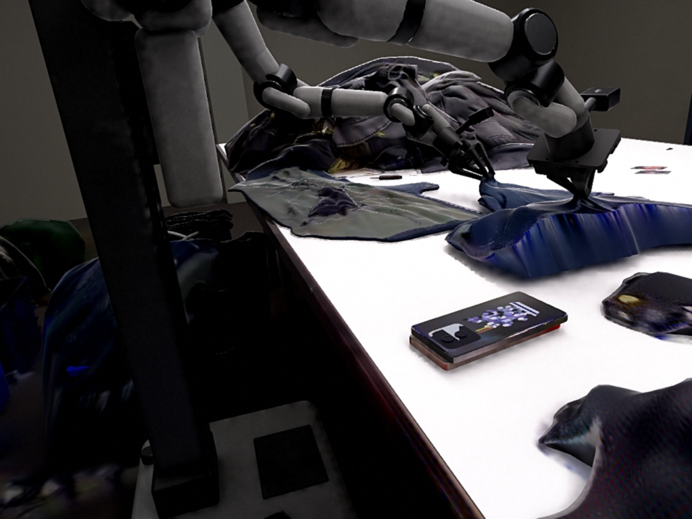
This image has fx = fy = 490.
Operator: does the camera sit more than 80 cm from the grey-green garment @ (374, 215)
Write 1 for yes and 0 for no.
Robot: 1
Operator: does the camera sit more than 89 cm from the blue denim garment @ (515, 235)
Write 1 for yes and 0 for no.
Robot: 0
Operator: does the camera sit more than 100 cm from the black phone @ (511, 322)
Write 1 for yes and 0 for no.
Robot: 0
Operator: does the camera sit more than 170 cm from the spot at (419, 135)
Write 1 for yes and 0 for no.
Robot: 0
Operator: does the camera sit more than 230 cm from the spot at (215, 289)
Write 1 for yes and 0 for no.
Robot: 0
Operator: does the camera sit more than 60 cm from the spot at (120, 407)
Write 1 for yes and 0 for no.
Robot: 1
